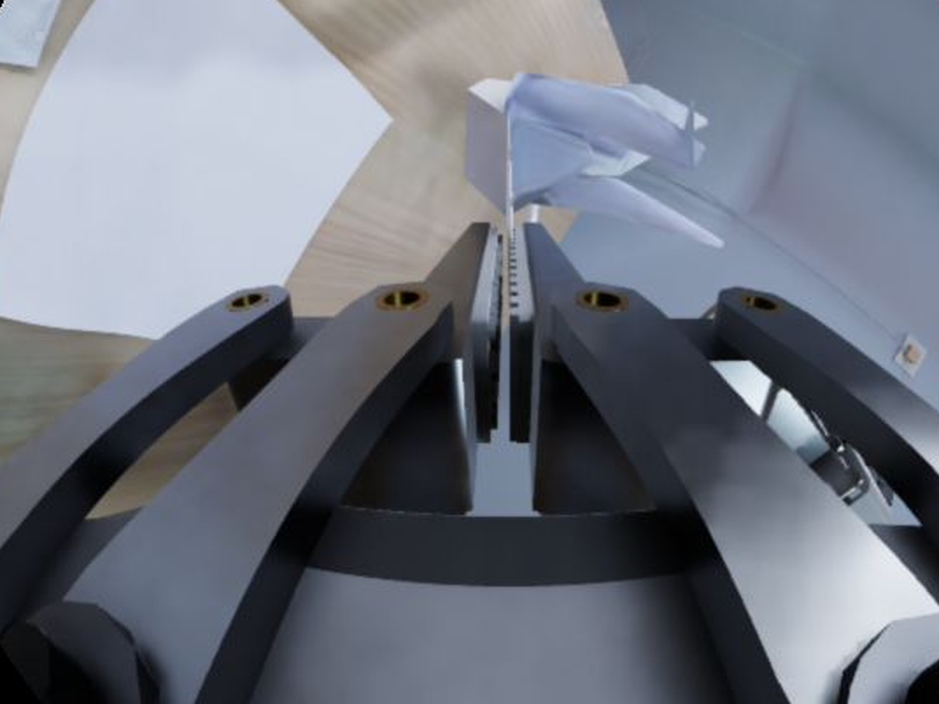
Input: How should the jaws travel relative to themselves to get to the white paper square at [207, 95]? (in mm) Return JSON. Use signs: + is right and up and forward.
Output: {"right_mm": -151, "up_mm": 73, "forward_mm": 85}
